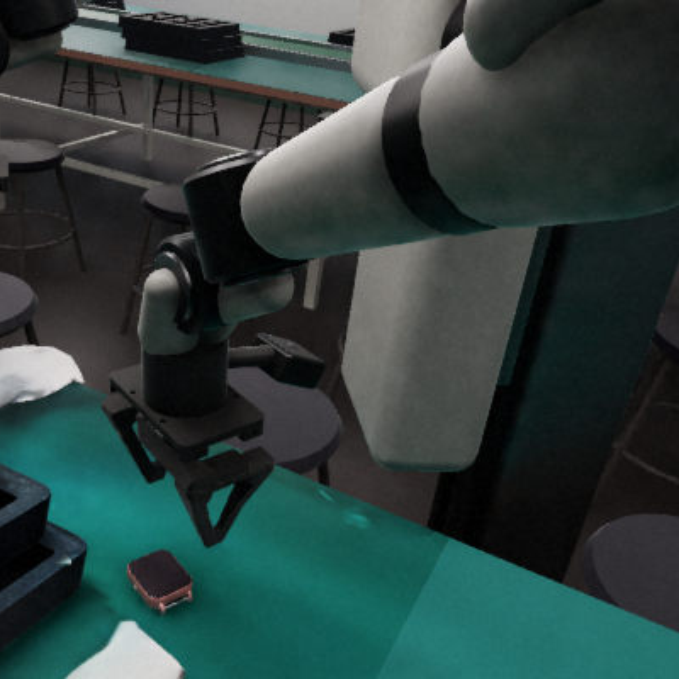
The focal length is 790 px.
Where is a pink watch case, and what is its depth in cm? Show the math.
Position in the image: (151, 586)
Edges: (138, 592), (184, 569)
Size in pixels = sqrt((184 - 138)^2 + (592 - 569)^2) = 51 px
True size ≈ 4.0 cm
Distance from the camera = focal length * true size / size in pixels = 790 * 4.0 / 51 = 62.0 cm
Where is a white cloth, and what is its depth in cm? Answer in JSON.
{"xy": [0, 372], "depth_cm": 86.6}
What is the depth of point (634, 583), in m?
1.077
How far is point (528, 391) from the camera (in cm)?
67.1
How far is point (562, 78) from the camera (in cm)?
19.8
